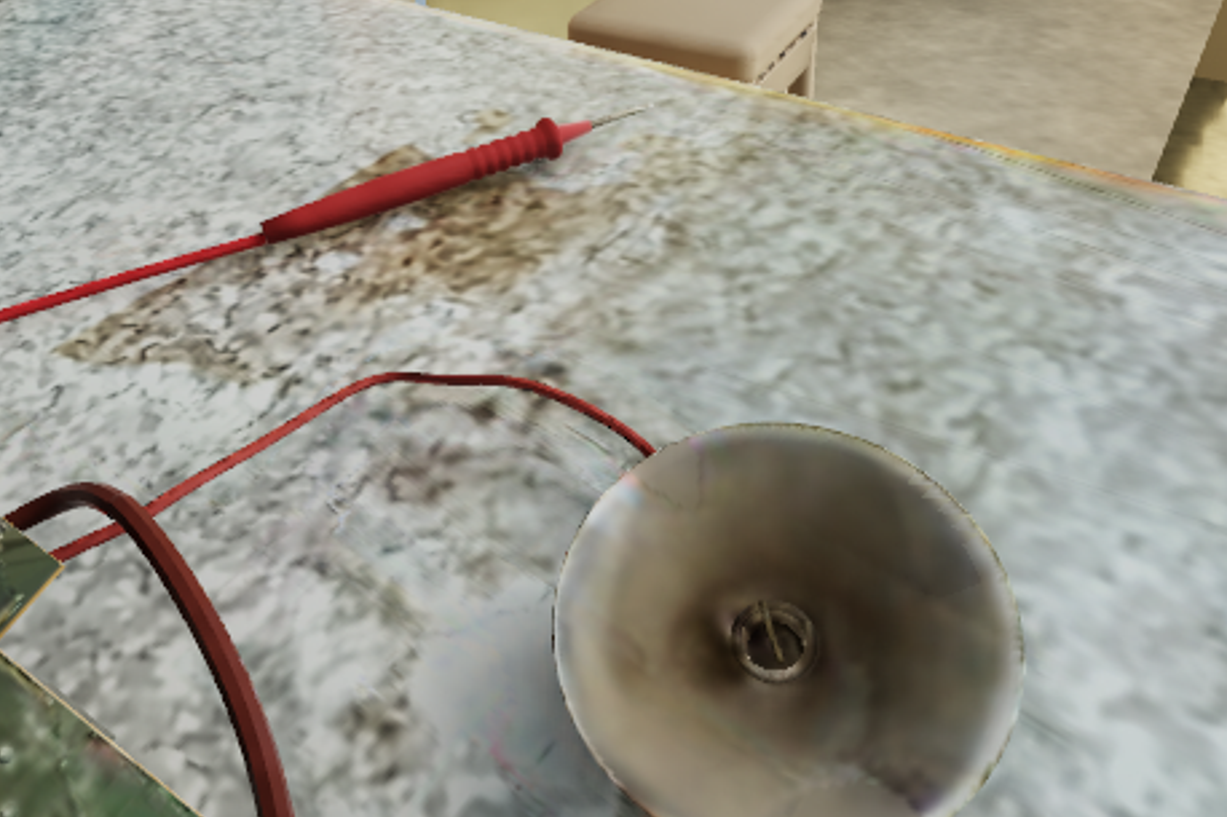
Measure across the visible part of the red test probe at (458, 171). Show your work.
Actual size: about 12.5 cm
Edge pixels: (265, 240), (647, 104)
Size in the image = sqrt((647 - 265)^2 + (240 - 104)^2) = 405 px
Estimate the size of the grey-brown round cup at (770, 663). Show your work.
Actual size: about 5.8 cm
Edge pixels: (632, 802), (945, 489)
Size in the image = sqrt((945 - 632)^2 + (802 - 489)^2) = 443 px
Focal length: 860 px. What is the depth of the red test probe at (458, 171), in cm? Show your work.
Distance from the camera = focal length * actual size / size in the image = 860 * 12.5 / 405 = 26.5 cm
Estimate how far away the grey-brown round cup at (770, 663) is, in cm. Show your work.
Distance from the camera = focal length * actual size / size in the image = 860 * 5.8 / 443 = 11.3 cm
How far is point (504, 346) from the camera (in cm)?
20.2
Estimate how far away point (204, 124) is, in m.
0.304
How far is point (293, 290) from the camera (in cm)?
22.7
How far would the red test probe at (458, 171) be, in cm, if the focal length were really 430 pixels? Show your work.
Distance from the camera = focal length * actual size / size in the image = 430 * 12.5 / 405 = 13.3 cm
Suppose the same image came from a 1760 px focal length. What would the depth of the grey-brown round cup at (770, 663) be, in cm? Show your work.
Distance from the camera = focal length * actual size / size in the image = 1760 * 5.8 / 443 = 23.0 cm
